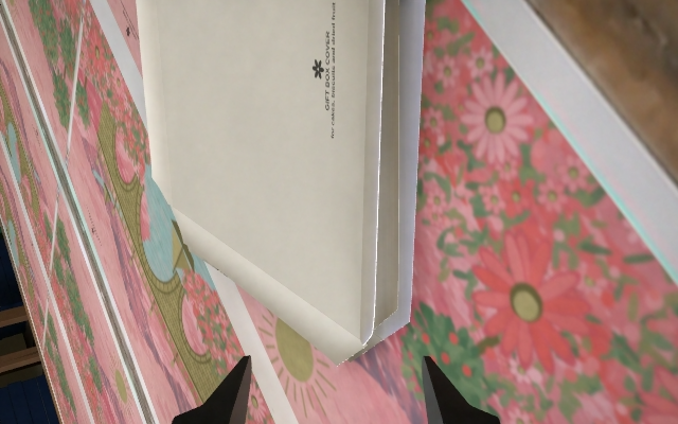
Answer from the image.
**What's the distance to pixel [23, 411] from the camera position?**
roughly 181 cm

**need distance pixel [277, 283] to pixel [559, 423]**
roughly 14 cm

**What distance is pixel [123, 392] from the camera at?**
roughly 60 cm

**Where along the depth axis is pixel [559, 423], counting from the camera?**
roughly 18 cm

